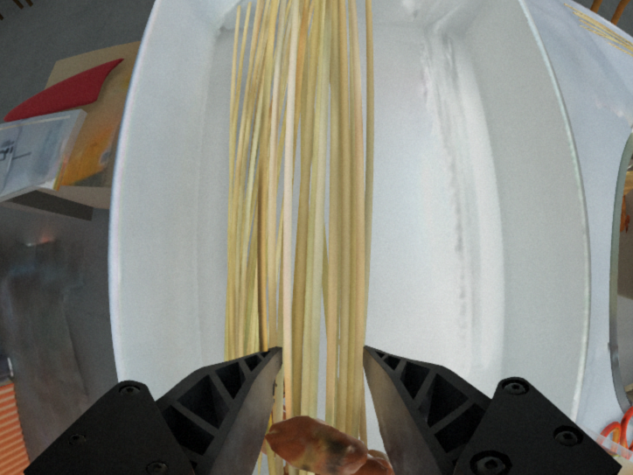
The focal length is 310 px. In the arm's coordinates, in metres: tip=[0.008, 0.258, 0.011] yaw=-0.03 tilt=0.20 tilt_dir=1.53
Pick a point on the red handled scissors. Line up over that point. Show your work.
Red handled scissors: at (605, 429)
Going straight down, the gripper lands at: (322, 316)
Error right in the picture ≈ 0.285 m
Error up in the picture ≈ -0.150 m
Picture right, in the arm's axes = (cos(yaw), sin(yaw)) = (cos(-0.03), sin(-0.03)) = (1.000, -0.030)
Picture up, in the arm's axes = (-sin(yaw), cos(yaw)) = (0.030, 1.000)
Move = error right · picture right + error up · picture up = 0.285 · (1.000, -0.030) + (-0.150) · (0.030, 1.000) = (0.280, -0.159) m
Goal = tip + move = (0.008, 0.258) + (0.280, -0.159) = (0.288, 0.099) m
Length of the move = √(0.280² + (-0.159)²) = 0.322 m
Lined up to begin with (within 0.02 m)? 0.322 ≥ 0.02, so no
